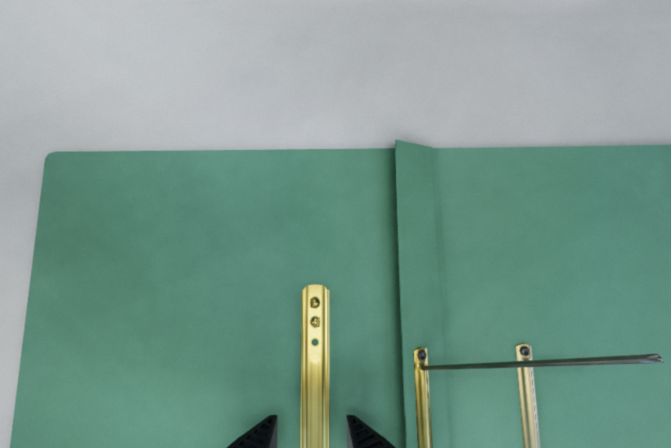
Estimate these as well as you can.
Determine the lateral and vertical displacement of the end effector required to align it with the gold metal clip strip at (313,360) in the gripper frame. Slide 1 mm right and 35 mm up.
Alignment to the surface at (348,228), two components please: lateral and vertical. I'd say 23 mm right and 115 mm up.
Give the lateral move that would center the gripper on the surface at (658,423). Just about 201 mm right.
remaining end effector advance to the surface at (658,423)? 14 mm from the fingertips.
